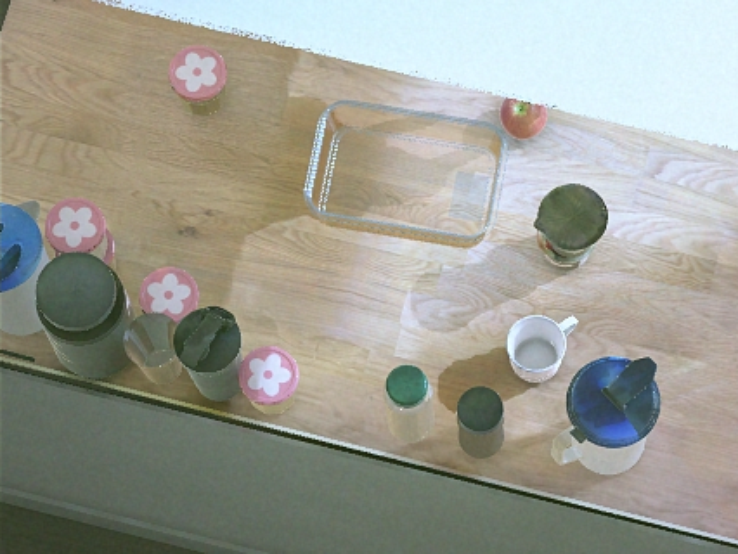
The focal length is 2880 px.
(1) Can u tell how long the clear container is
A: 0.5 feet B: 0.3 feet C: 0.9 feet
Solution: C
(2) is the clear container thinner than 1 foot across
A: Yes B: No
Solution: A
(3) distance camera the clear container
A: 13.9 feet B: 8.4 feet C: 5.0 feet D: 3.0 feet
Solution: A
